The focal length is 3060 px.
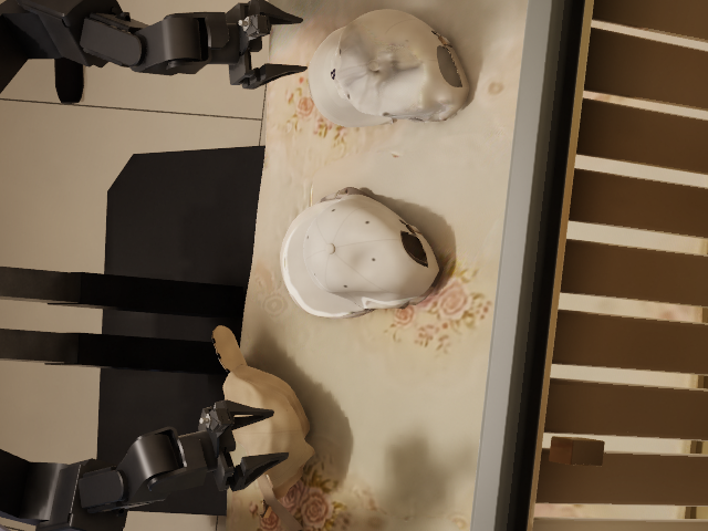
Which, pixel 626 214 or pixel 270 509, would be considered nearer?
pixel 626 214

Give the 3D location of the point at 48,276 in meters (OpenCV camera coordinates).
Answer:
(-0.470, 0.016, 4.703)

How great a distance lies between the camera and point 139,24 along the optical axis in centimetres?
425.8

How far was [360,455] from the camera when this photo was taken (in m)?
4.42

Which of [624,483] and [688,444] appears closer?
[624,483]

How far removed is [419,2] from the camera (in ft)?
14.44

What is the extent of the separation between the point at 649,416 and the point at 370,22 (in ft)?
2.75

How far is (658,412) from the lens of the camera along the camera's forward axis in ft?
12.33

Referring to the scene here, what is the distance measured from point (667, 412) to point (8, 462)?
110.0 cm

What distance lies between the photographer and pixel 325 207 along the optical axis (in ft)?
14.58

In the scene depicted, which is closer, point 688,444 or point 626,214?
point 626,214

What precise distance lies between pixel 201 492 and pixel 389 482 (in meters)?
0.73

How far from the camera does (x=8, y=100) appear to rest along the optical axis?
582.9 centimetres

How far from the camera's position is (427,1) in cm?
439.1

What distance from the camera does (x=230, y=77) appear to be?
166.09 inches

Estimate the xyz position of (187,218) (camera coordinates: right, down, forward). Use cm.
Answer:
(-27.8, -7.8, 510.6)

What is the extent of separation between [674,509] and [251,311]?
0.85 m
